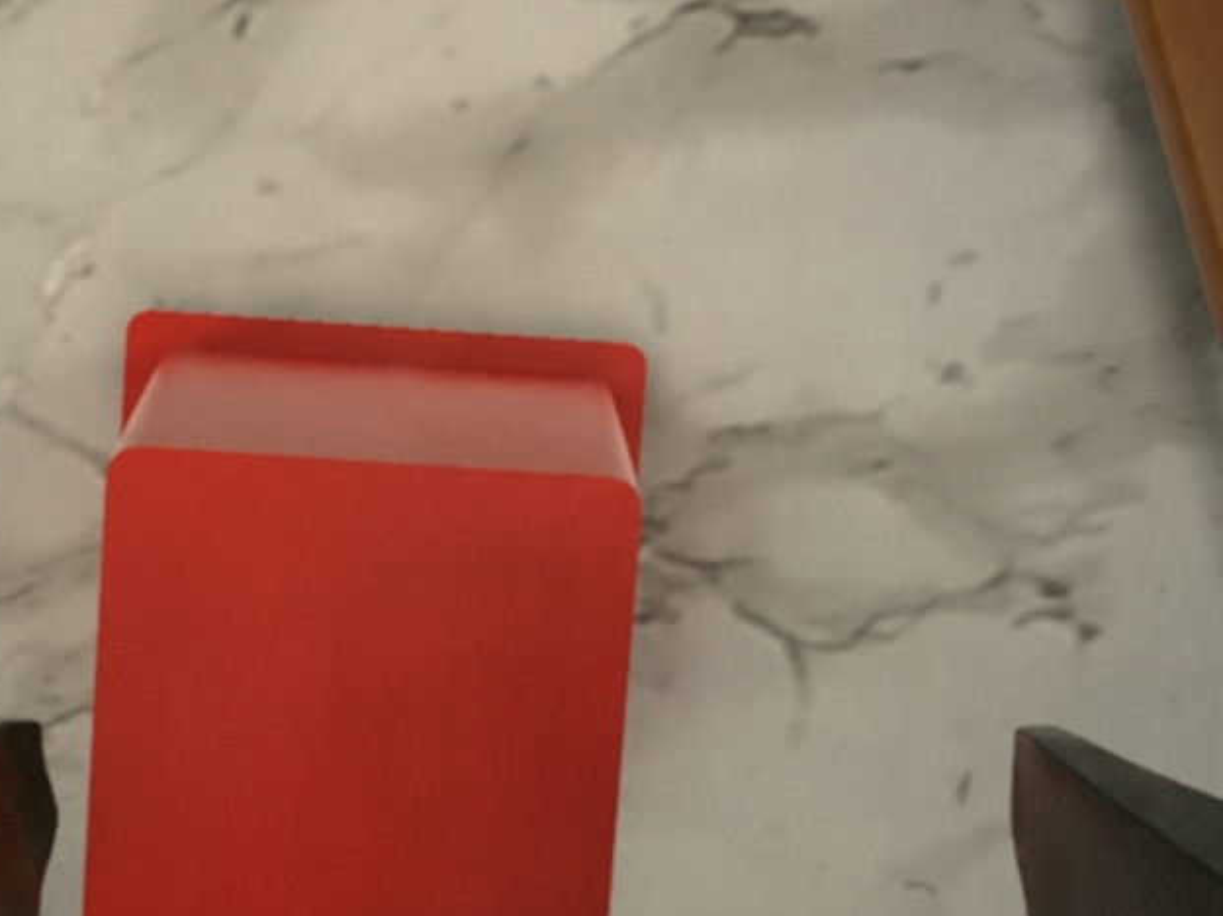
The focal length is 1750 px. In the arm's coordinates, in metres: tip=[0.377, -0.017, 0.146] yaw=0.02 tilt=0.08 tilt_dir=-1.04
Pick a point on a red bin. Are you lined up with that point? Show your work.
Red bin: at (400, 811)
Spot straight below the gripper: (479, 713)
Error right in the picture ≈ -0.009 m
Error up in the picture ≈ -0.012 m
Picture right, in the arm's axes = (cos(yaw), sin(yaw)) = (cos(0.02), sin(0.02)) = (1.000, 0.020)
Picture up, in the arm's axes = (-sin(yaw), cos(yaw)) = (-0.020, 1.000)
Move = error right * picture right + error up * picture up = -0.009 * (1.000, 0.020) + (-0.012) * (-0.020, 1.000) = (-0.009, -0.012) m
Goal = tip + move = (0.377, -0.017) + (-0.009, -0.012) = (0.368, -0.029) m
Length of the move = sqrt((-0.009)^2 + (-0.012)^2) = 0.015 m
Lined up (within 0.02 m)? 0.015 < 0.02, so yes
